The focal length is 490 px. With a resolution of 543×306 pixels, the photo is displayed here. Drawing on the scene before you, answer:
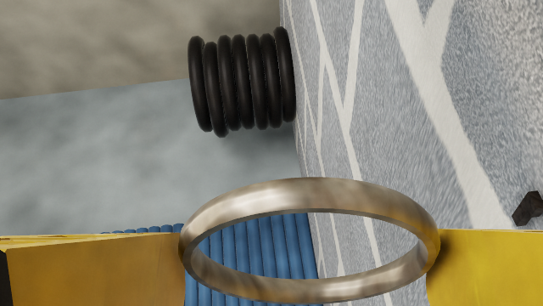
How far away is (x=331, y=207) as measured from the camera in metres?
0.074

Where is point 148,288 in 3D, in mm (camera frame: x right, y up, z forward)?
(-19, -20, 74)

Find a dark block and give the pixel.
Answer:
[531,200]

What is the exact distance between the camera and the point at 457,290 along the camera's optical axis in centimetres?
8.6

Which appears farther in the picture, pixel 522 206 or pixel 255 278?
pixel 522 206

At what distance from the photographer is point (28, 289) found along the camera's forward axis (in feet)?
0.134

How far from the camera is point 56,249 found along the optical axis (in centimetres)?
4.6

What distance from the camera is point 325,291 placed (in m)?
0.112

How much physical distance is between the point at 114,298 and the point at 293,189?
3.0 centimetres

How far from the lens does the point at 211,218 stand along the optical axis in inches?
3.14

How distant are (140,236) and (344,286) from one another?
0.186 feet

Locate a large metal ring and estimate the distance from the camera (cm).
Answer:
(305, 290), 11.3 cm

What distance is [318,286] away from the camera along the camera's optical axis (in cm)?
11.3

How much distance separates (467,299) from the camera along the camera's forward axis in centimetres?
8.2

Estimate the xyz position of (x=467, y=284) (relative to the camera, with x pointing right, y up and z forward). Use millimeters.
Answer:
(33, -22, 82)

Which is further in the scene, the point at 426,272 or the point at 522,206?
the point at 522,206

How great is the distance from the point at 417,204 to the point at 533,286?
22 mm

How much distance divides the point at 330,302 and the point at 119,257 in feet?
0.207
